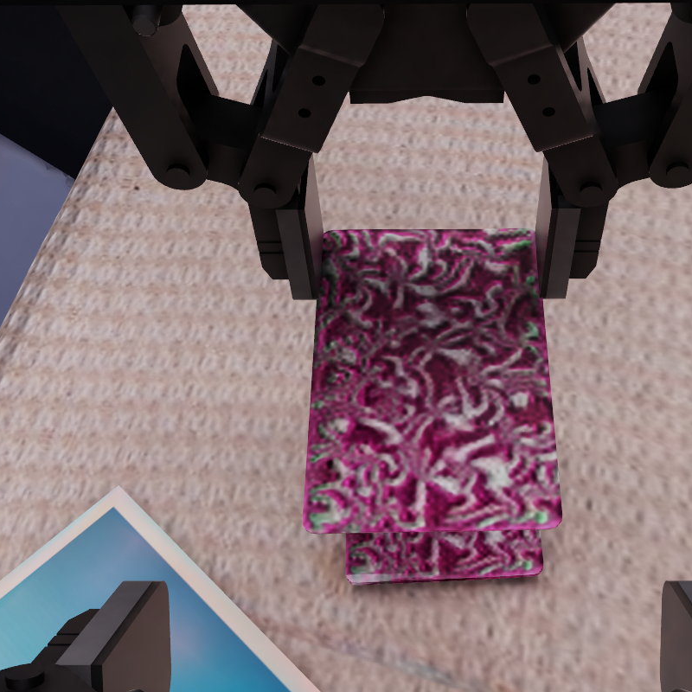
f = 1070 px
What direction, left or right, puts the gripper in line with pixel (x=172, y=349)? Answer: left
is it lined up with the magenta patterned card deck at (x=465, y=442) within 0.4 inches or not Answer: no
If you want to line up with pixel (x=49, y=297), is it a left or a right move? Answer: left
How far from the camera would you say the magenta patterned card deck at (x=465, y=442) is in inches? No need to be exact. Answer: 10
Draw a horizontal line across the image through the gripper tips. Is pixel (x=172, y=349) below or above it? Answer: above
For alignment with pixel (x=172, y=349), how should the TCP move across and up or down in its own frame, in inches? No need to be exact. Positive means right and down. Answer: -3, -1
